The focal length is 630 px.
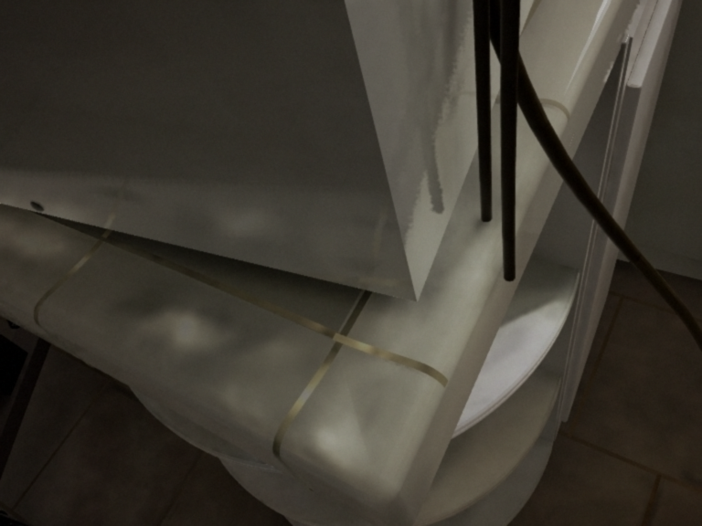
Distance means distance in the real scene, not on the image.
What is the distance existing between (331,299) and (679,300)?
27.0 cm

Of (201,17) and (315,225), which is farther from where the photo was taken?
(315,225)

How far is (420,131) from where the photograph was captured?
0.215m

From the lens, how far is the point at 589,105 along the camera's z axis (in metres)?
0.372

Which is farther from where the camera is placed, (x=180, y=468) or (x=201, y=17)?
(x=180, y=468)

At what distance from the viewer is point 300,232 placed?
0.805ft

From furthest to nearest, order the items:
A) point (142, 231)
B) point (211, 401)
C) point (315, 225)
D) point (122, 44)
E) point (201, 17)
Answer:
point (142, 231), point (211, 401), point (315, 225), point (122, 44), point (201, 17)

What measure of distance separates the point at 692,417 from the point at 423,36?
114.7cm

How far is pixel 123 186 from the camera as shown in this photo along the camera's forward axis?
0.889 ft

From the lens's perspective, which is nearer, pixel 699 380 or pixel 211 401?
pixel 211 401

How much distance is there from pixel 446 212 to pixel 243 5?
0.455 feet

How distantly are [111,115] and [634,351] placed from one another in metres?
1.190

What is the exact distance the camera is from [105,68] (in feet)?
0.667

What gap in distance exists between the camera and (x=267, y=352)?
0.282m

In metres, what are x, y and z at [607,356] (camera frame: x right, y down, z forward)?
(0.493, 0.180, 1.216)

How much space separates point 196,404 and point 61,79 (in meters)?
0.142

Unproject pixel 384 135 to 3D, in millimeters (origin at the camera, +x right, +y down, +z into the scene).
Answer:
(10, -37, 185)

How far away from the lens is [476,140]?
0.295 metres

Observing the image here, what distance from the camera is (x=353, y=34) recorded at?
0.153m

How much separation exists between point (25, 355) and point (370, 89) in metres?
1.281

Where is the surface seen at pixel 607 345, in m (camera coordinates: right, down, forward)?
(0.498, 0.161, 1.228)

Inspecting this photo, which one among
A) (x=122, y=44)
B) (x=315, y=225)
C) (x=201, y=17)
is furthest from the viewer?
(x=315, y=225)

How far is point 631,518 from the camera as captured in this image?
1.054m
